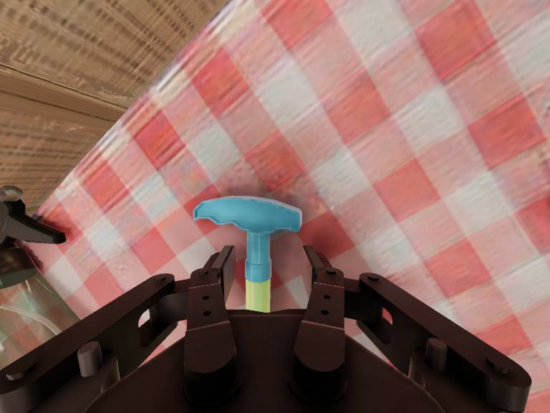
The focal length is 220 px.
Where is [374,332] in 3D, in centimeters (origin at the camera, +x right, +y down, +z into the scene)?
(4.3, 5.5, 9.7)

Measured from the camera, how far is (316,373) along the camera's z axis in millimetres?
49

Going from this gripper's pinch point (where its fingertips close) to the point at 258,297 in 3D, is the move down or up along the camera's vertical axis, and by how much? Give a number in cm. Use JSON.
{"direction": "down", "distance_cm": 2.6}

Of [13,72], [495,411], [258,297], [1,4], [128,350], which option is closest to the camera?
[495,411]

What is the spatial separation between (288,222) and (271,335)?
82mm

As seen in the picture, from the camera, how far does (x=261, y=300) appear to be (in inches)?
6.05

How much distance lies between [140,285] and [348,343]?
87 mm

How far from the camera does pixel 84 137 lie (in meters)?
0.467

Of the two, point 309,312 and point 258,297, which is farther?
point 258,297

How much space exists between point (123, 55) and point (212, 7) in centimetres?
20.5

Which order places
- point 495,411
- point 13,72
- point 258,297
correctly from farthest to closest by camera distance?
point 13,72 → point 258,297 → point 495,411

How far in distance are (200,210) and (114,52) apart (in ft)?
1.334

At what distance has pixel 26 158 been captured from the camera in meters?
0.444

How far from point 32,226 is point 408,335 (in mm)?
263

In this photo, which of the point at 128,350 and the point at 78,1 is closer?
the point at 128,350

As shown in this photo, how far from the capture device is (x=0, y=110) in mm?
320

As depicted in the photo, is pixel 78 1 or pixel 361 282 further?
pixel 78 1

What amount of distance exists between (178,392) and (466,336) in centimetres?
8.4

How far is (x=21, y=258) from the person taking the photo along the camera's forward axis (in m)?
0.191

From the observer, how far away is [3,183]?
0.492 meters

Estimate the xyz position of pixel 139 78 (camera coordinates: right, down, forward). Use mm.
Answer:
(-272, -257, 446)

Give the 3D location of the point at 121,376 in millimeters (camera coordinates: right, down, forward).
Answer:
(-53, 59, 77)

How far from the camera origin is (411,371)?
0.069 meters

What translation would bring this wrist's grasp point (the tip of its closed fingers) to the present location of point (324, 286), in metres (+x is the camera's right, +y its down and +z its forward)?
(0.024, -0.006, -0.063)

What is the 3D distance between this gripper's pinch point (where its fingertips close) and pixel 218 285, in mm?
65

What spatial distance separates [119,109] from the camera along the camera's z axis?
427 millimetres

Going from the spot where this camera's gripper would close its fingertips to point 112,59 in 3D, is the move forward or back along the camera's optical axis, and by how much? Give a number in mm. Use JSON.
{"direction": "forward", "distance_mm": 231}
